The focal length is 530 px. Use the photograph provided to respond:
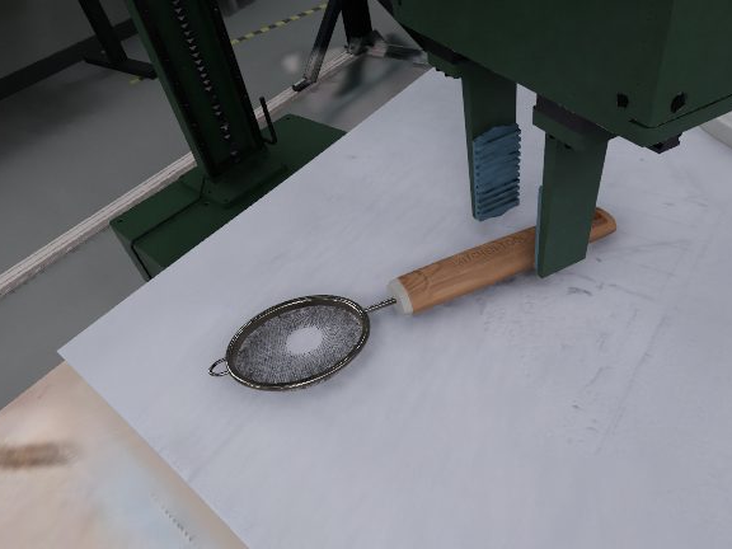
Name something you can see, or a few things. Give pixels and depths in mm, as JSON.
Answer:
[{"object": "wooden handled mesh strainer", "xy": [442, 281], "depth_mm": 250}]

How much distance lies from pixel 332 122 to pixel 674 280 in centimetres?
161.3

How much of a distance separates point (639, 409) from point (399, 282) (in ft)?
0.365

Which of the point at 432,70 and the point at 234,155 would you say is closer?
the point at 432,70

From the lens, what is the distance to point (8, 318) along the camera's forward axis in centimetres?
131.9

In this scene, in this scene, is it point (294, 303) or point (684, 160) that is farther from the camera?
point (684, 160)

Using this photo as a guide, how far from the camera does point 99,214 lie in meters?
1.559

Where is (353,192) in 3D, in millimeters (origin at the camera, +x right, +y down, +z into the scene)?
(-8, -54, 348)

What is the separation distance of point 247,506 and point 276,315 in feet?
0.309

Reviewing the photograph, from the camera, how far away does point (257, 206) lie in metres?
0.356

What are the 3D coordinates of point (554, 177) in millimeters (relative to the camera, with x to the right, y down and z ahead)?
(71, -37, 202)

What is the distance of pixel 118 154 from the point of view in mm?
1878

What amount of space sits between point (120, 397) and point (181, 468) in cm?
5.8

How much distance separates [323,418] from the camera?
228mm

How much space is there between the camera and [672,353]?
223 mm

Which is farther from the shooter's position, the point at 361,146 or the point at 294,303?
the point at 361,146

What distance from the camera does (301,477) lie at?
0.211 metres

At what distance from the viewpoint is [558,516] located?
18.5cm
